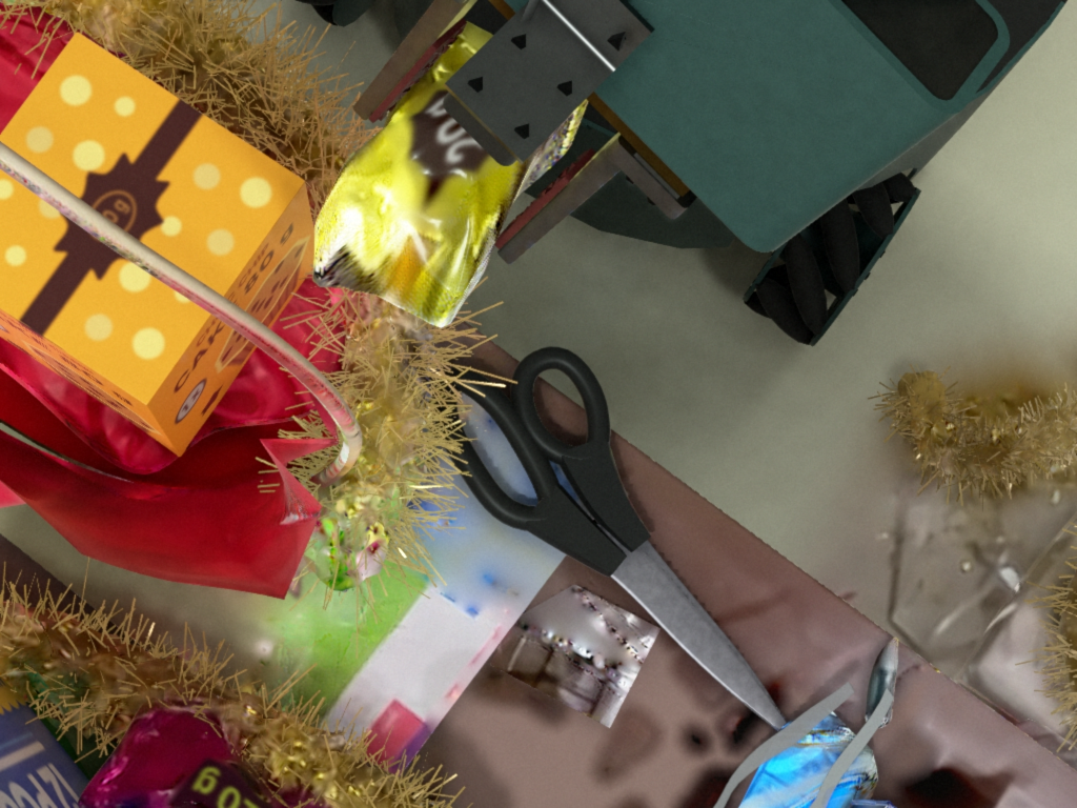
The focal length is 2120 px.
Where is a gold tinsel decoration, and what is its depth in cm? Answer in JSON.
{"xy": [92, 660], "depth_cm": 71.9}
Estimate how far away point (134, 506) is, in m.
0.729
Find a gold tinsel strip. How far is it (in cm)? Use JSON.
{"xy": [351, 531], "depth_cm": 71.9}
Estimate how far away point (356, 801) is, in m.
0.713
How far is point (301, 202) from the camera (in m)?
0.653
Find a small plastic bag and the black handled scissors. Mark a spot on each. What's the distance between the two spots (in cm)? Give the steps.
Small plastic bag: at (589, 629), depth ≈ 79.4 cm
Black handled scissors: at (621, 547), depth ≈ 79.3 cm
Gap in the image plane ≈ 3.3 cm
Depth gap = 79.4 − 79.3 = 0.1 cm
Straight-line distance = √(gap in the image plane² + depth gap²) = √(3.3² + 0.1²) = 3.3 cm
